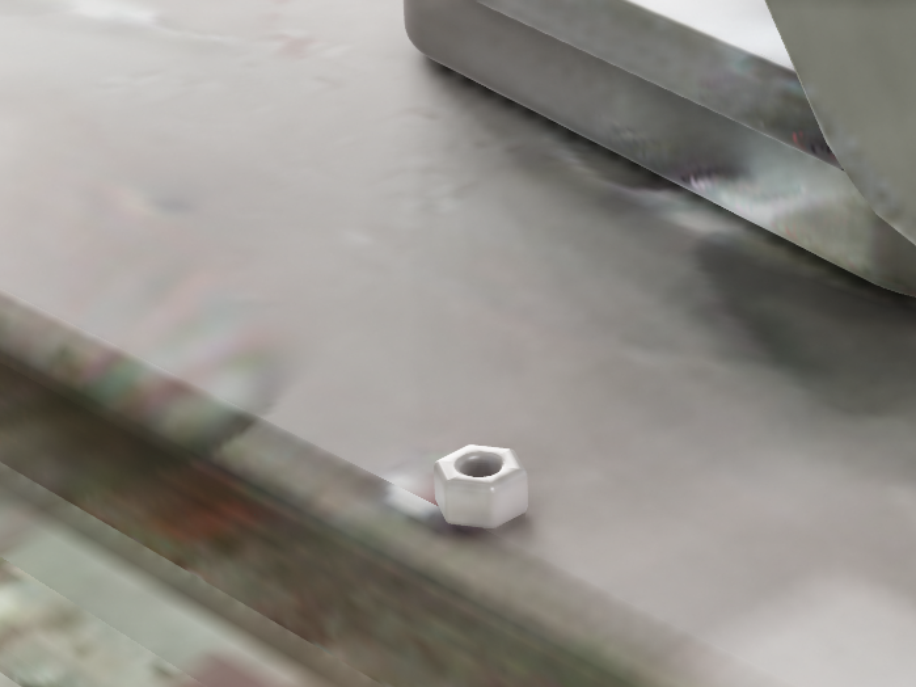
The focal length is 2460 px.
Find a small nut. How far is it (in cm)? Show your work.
Position in the image: (477, 494)
Edge pixels: (435, 486), (528, 486)
Span in the image = 528 - 435 = 93 px
True span ≈ 1.0 cm
Depth = focal length · true span / span in the image = 2460 · 1.0 / 93 = 26.5 cm
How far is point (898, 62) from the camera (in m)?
0.160
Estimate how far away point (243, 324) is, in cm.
31.9
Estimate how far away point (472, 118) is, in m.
0.375
